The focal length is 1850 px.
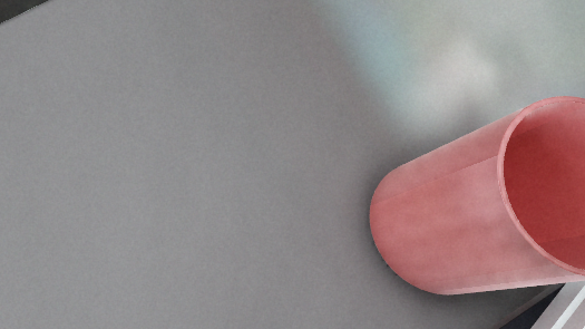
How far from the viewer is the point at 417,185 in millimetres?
597

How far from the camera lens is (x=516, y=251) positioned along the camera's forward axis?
55.2cm

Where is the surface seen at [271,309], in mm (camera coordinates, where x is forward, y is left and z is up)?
(616, 7, -48)

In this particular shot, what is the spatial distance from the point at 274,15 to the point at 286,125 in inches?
1.51

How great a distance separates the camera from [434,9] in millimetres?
659

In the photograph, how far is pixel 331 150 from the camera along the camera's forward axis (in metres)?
0.634

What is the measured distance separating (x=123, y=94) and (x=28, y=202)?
0.048 metres

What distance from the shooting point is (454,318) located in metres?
0.642

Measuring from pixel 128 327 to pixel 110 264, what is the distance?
21 mm

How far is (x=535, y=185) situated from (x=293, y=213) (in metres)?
0.082

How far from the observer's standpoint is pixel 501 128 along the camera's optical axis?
54.9 cm

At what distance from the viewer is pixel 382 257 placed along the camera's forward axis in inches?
24.89

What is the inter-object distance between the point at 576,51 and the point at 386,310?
0.414ft

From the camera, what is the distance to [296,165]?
628mm

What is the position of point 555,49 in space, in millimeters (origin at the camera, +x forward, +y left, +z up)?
(676, -97, 42)

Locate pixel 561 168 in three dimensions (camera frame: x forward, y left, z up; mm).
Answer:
(603, -88, -1)

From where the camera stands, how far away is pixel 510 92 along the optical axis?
0.666 metres

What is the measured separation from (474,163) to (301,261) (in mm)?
90
